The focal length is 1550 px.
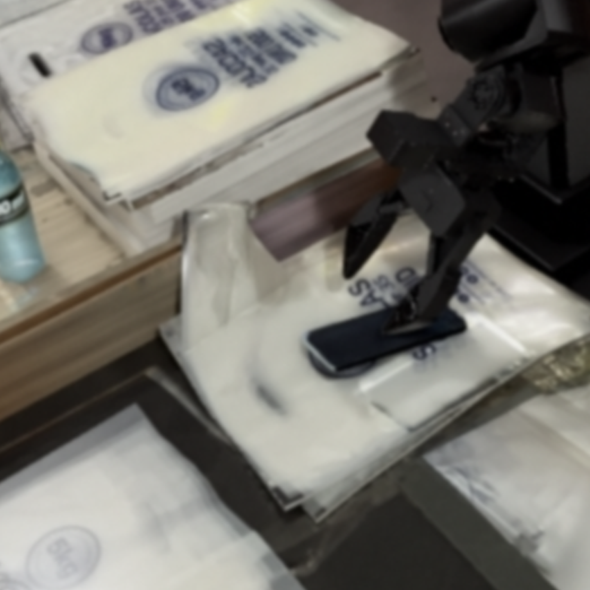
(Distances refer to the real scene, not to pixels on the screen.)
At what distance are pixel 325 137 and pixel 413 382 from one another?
32.9 centimetres

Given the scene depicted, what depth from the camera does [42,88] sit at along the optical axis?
177.6 cm

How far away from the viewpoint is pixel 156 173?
1605 millimetres

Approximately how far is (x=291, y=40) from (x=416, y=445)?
0.55 metres

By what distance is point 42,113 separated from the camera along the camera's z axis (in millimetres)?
1740

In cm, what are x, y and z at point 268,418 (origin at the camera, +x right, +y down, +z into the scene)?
(-2.6, 11.8, 149.4)

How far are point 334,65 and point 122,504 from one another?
55.1cm

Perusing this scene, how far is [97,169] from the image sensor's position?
64.47 inches

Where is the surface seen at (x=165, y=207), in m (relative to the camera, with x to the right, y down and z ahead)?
(-0.134, -0.091, 1.603)

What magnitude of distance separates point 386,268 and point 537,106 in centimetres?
32.0

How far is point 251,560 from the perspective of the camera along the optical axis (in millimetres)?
1374

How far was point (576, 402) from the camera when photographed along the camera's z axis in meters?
1.46

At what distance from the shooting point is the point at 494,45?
1.37 meters

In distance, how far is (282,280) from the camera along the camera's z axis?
1.60m

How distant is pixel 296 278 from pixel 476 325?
0.631 ft

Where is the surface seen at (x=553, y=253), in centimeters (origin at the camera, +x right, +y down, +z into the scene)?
(37.4, -6.0, 224.8)

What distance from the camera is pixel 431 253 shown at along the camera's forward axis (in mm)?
1416

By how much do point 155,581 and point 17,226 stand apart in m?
0.44
